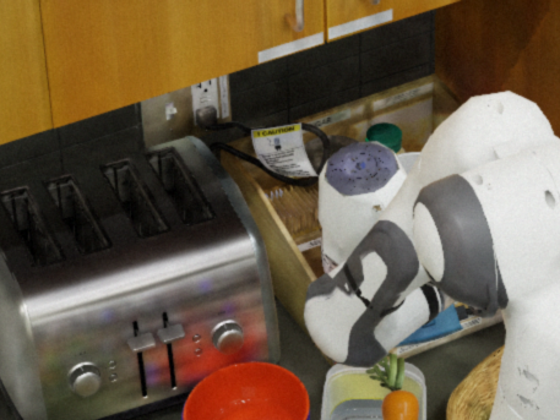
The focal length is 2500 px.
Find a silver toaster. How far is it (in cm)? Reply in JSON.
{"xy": [141, 314], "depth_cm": 272.2}
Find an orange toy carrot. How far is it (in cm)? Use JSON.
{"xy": [393, 407], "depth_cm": 273.1}
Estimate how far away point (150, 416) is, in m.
2.824
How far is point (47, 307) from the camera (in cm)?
268.2
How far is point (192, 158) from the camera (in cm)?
284.9
